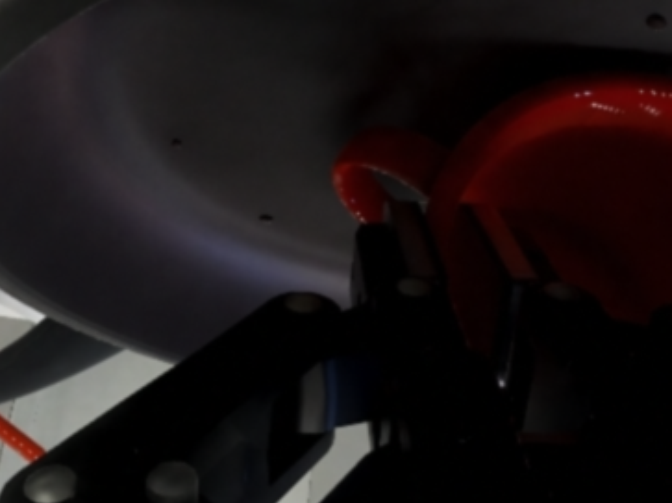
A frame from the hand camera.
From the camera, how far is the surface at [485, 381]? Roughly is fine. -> 0.10 meters
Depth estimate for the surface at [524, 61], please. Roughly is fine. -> 0.18 meters
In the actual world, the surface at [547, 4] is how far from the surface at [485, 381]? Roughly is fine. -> 0.10 meters
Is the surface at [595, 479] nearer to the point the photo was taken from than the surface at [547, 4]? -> yes
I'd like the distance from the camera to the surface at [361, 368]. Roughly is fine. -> 0.12 meters
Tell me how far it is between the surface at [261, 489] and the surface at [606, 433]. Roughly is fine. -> 0.05 meters
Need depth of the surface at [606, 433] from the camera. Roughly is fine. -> 0.10 meters
